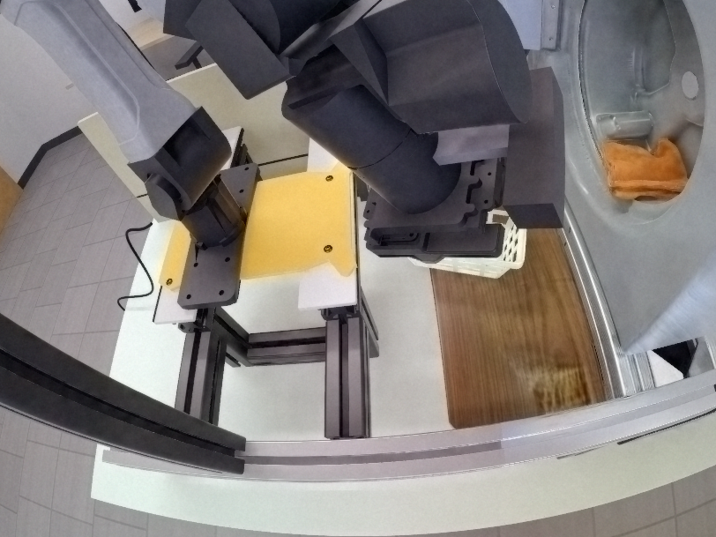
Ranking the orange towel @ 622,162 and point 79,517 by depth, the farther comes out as point 79,517.
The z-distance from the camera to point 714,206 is 0.170 m.
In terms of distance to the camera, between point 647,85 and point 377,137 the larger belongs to point 647,85.
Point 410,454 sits 0.328 m from the camera.
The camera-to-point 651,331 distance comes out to 0.270 m.
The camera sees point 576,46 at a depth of 0.350 m.
